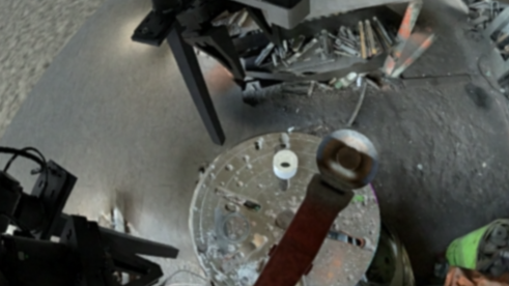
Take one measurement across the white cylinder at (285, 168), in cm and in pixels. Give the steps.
Actual span: about 4.2 cm
Edge pixels: (285, 150), (285, 179)
Apparent span = 179 - 150 = 29 px
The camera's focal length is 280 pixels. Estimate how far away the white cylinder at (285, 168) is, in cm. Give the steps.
Distance = focal length * actual span / apparent span = 280 * 4.2 / 29 = 40.6 cm
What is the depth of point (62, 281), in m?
0.13
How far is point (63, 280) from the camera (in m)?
0.13
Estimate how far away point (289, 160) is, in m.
0.41
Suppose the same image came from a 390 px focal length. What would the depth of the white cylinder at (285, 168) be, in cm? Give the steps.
Distance = focal length * actual span / apparent span = 390 * 4.2 / 29 = 56.5 cm
